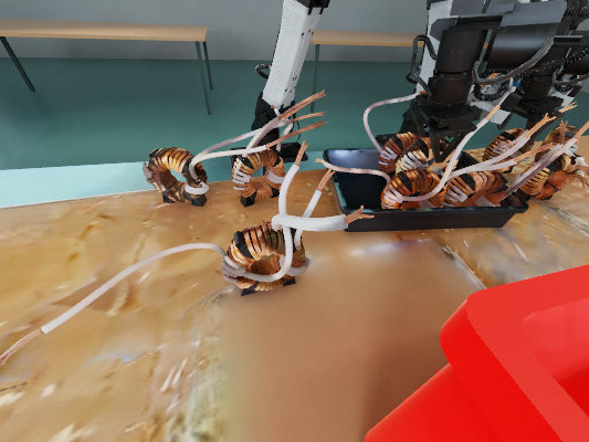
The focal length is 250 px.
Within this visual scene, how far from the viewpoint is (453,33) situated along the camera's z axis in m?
0.343

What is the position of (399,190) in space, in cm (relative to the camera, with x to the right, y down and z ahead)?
(18.4, -5.3, 44.7)

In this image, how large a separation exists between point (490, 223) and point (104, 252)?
2.387ft

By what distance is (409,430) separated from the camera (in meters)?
0.133

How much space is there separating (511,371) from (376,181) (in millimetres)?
602

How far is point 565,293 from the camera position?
8.8cm

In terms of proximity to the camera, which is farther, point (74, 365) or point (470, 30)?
point (470, 30)

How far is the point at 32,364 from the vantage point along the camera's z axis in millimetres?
304

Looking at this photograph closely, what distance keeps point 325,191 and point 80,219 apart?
19.86 inches

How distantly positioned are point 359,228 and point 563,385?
32.6 centimetres

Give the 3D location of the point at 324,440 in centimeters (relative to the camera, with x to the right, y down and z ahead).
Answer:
(3.1, 22.7, 26.4)

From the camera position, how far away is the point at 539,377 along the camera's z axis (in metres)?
0.067

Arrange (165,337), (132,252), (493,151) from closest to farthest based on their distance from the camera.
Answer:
(165,337)
(132,252)
(493,151)

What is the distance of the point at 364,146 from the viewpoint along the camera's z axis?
2542mm

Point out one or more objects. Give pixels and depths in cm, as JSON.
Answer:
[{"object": "toroid", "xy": [161, 161], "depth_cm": 46.9}]

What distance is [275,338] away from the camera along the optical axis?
339 mm

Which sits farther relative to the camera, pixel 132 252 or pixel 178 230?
pixel 178 230

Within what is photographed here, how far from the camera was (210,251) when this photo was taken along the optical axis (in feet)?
1.470
